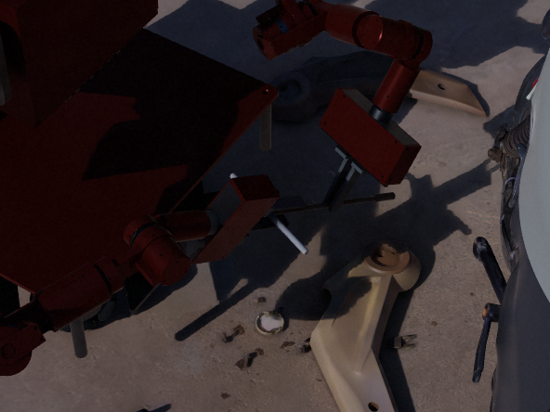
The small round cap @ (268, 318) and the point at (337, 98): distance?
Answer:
41 centimeters
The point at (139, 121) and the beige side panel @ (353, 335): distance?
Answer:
50 centimeters
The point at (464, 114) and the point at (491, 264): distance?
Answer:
54 centimeters
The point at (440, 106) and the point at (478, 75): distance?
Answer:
12 centimeters
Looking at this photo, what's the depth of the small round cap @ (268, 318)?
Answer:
233 centimeters
